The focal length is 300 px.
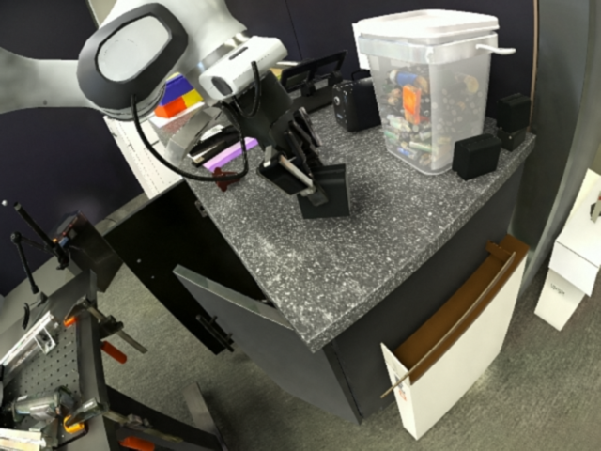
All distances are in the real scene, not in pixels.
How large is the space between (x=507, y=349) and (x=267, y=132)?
1.213 meters

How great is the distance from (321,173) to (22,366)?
78.5cm

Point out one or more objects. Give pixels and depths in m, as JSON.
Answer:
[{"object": "black battery block", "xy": [335, 190], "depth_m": 0.379}, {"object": "cabinet door", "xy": [269, 352], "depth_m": 0.583}, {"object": "open box", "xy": [419, 391], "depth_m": 0.549}]

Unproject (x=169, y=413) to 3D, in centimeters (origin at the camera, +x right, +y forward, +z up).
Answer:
(-58.1, 108.5, -83.5)

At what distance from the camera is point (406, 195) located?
461 mm

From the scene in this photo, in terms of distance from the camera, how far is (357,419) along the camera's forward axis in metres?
0.753

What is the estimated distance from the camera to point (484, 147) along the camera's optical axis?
1.339 ft

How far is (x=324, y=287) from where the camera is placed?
37.7 cm

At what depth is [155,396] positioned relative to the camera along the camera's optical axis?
116.0cm

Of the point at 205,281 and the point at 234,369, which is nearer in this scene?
the point at 205,281

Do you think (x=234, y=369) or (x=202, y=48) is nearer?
(x=202, y=48)

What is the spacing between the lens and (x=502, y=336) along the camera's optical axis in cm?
84.9

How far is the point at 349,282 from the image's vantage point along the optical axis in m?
0.373

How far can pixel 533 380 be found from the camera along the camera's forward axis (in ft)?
2.668

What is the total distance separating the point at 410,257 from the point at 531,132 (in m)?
0.449

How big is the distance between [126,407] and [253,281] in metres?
0.638

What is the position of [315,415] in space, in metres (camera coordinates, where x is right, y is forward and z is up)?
(0.058, 0.985, -0.711)

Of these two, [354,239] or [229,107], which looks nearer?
[229,107]
